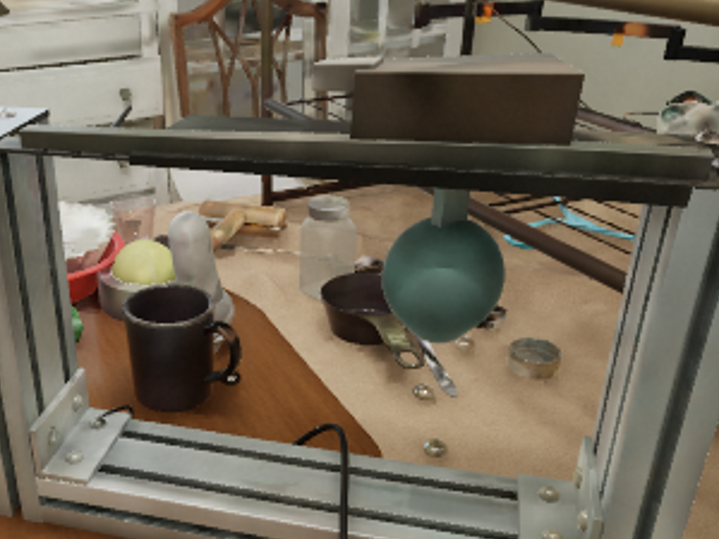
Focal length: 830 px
The 3D distance between the surface at (x=480, y=293) and the surface at (x=583, y=379) comes to 346mm.
Between the surface at (x=480, y=293) and the jar near (x=322, y=262), the one lying at greater depth is the jar near (x=322, y=262).
The distance between the lens and the surface at (x=387, y=497) is 527mm.
From the jar near (x=322, y=262) to the surface at (x=446, y=480) it is 331mm.
Between the surface at (x=446, y=480) and the surface at (x=473, y=180), the nearer to the camera turns out to be the surface at (x=473, y=180).
Going straight from the surface at (x=94, y=353) to the surface at (x=387, y=497) covers 339mm.
The depth offset of the surface at (x=583, y=379) relative to the surface at (x=58, y=394) is 214mm.
